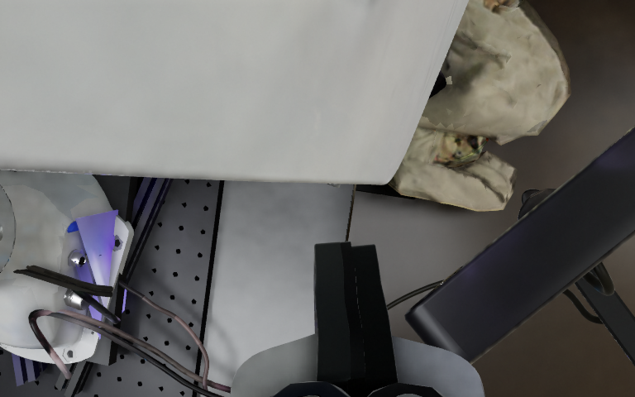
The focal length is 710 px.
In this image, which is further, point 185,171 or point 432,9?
point 432,9

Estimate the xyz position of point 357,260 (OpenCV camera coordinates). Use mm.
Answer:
(7, 11, 122)

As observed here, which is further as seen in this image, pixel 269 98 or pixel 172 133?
pixel 269 98

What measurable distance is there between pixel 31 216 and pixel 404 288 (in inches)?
50.09

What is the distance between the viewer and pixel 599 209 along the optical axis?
0.305 metres

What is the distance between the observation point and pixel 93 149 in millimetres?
81

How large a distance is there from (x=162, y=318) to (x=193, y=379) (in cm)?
7.3

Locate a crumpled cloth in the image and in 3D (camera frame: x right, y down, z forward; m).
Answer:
[453, 144], at (0.290, -0.116, 1.516)

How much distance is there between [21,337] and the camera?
701 millimetres

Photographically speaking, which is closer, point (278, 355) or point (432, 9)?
point (278, 355)

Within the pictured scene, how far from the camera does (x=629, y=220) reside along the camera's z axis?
0.303 metres

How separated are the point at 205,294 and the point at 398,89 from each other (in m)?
0.559

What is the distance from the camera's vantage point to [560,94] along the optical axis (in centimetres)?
142.3

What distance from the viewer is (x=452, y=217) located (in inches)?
69.58

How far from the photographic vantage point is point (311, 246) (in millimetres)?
749

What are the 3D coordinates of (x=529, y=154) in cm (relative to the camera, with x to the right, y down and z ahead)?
(51.3, -10.7, 171.8)

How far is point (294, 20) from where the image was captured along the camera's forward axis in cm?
12.4

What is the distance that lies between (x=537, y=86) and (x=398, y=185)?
35.3 cm
